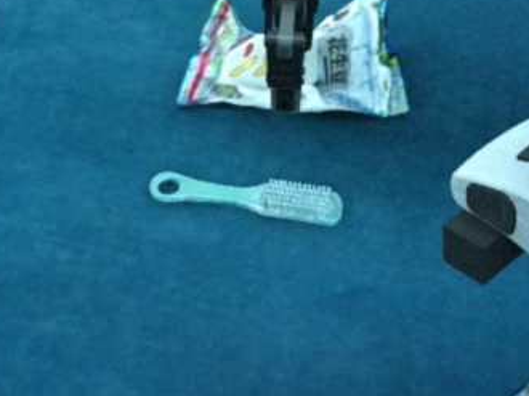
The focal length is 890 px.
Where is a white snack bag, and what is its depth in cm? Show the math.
Pixel: (345, 71)
Opposite edges: (339, 8), (353, 110)
Apparent size = √((353 - 339)² + (110 - 8)²) = 103 px
Real size ≈ 9.4 cm
Distance = focal length · real size / apparent size = 890 · 9.4 / 103 = 81.2 cm
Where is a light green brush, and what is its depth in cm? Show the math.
Pixel: (270, 199)
Opposite edges: (150, 180), (341, 208)
Apparent size = √((341 - 150)² + (208 - 180)²) = 193 px
Real size ≈ 16.1 cm
Distance = focal length · real size / apparent size = 890 · 16.1 / 193 = 74.2 cm
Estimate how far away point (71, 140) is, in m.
0.806
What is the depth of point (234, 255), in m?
0.710
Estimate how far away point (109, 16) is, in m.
0.931
